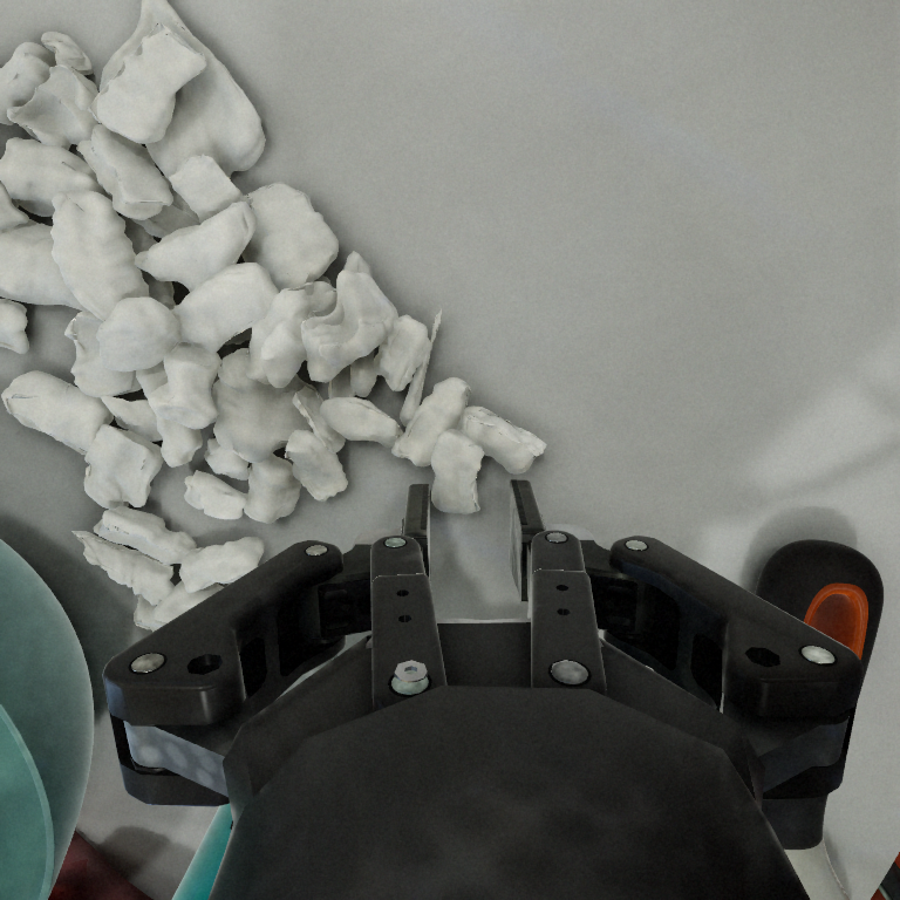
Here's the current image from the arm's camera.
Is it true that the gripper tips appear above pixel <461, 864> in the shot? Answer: yes
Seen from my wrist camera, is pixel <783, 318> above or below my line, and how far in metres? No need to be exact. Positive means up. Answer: 0.06
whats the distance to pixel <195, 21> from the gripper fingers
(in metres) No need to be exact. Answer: 0.15
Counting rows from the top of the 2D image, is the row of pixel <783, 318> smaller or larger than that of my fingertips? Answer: smaller
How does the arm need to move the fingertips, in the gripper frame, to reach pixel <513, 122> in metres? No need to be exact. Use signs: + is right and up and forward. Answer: (0.01, 0.11, 0.01)
